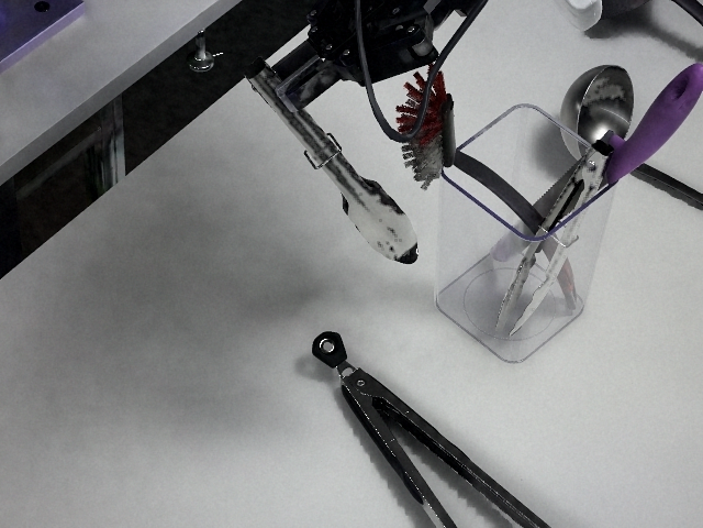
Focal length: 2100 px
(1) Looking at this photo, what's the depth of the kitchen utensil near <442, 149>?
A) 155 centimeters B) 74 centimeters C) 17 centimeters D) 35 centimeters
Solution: A)
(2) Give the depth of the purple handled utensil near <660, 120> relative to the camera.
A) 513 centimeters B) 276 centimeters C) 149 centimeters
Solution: C)
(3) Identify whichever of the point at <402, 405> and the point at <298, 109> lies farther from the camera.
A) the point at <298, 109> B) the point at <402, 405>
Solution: B)
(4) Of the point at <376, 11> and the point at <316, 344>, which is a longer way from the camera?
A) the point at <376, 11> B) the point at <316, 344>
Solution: B)
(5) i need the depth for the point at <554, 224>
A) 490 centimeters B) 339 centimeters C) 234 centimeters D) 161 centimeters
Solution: D)
